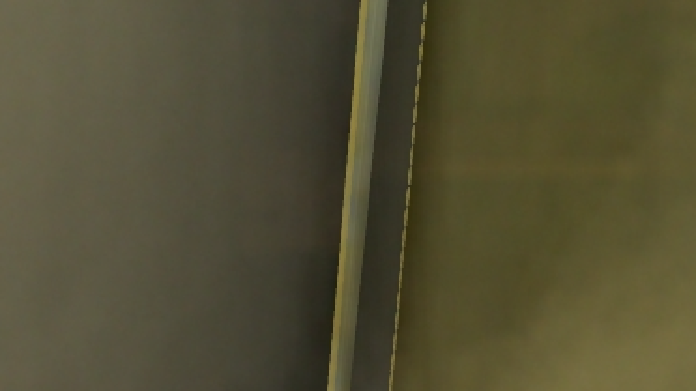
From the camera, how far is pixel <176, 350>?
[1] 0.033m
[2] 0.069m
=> 2
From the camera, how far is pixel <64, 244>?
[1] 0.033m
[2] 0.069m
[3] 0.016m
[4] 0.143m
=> 2
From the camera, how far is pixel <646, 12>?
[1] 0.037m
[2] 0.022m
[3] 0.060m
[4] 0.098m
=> 4
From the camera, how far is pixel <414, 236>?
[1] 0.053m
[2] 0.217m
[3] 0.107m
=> 3
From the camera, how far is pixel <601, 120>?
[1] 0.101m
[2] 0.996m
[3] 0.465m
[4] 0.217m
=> 1
